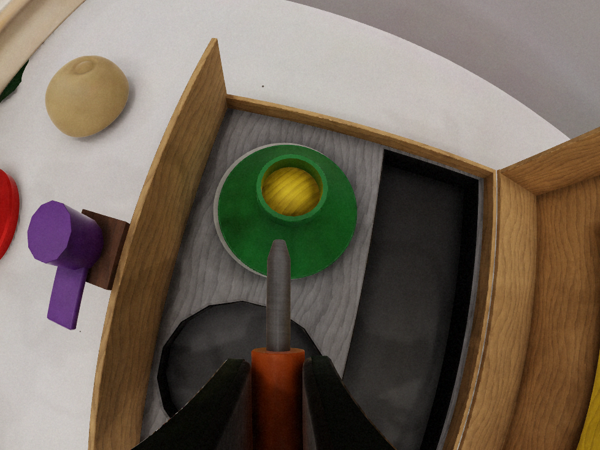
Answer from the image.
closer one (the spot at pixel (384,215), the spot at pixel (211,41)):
The spot at pixel (211,41)
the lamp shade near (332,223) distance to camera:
16 cm
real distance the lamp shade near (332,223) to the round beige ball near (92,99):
18 cm
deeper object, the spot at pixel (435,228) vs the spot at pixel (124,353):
The spot at pixel (435,228)
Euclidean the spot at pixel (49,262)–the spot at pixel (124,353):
6 cm
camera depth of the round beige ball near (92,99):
18 cm
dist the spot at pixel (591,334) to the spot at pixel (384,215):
15 cm
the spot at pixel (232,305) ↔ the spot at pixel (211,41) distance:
14 cm
